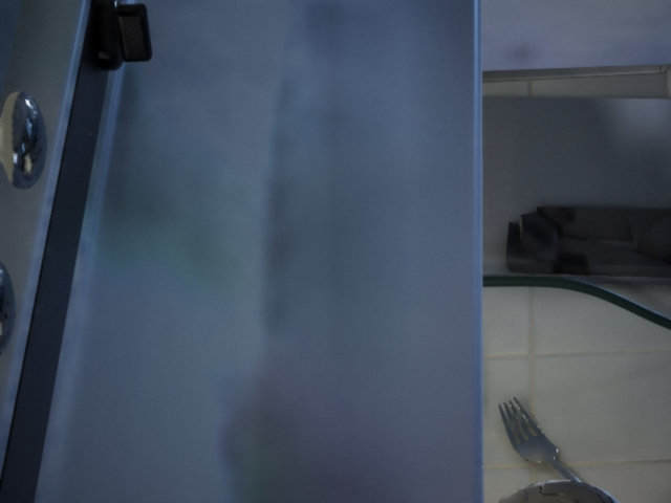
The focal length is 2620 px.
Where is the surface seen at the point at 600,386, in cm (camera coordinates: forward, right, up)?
(188.1, 19.0, -9.7)

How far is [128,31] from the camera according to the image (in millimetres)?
1004

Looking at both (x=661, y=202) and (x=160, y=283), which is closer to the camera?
(x=160, y=283)

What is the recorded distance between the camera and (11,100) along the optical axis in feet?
2.724

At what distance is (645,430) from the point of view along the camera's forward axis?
1845 mm

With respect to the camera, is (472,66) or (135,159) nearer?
(135,159)

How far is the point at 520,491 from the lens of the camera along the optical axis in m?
1.187

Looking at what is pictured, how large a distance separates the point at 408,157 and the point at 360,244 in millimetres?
61

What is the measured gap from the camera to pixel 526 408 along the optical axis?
187.1 centimetres

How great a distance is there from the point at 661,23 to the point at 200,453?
1.287m

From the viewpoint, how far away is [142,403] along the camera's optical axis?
92.1 centimetres

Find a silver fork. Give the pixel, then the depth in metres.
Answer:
[534, 450], 1.836 metres

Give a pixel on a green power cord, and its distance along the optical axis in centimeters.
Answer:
[527,281], 188.2 centimeters

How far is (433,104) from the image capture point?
1088 millimetres

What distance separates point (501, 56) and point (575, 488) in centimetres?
102.0

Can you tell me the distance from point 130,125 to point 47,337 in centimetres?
15.9

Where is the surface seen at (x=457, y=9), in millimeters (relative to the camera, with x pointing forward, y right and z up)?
(1142, 53, 105)

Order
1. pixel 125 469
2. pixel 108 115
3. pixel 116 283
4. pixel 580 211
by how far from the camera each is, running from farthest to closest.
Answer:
pixel 580 211, pixel 108 115, pixel 116 283, pixel 125 469

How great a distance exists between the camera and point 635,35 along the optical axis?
2.142m
